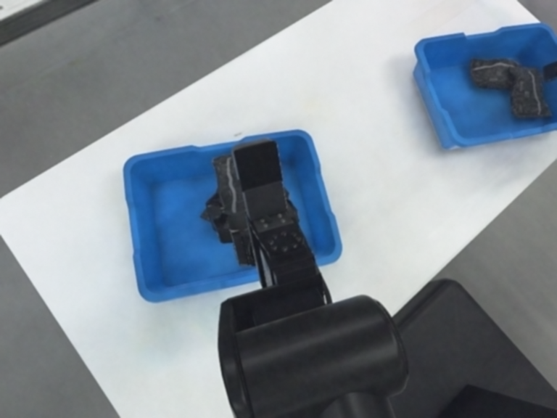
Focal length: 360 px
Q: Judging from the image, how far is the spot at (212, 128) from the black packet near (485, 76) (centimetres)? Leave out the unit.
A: 59.0
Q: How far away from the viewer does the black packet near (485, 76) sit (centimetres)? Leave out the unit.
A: 77.6
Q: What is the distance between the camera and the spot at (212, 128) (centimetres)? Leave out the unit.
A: 70.5
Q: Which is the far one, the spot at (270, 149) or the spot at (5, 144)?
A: spot at (5, 144)
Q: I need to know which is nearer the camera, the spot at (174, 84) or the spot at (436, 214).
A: spot at (436, 214)
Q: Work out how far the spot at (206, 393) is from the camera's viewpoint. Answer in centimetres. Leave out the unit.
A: 57.2
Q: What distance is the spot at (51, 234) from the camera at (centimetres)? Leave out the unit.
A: 61.6
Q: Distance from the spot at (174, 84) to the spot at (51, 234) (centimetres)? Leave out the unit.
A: 111.7
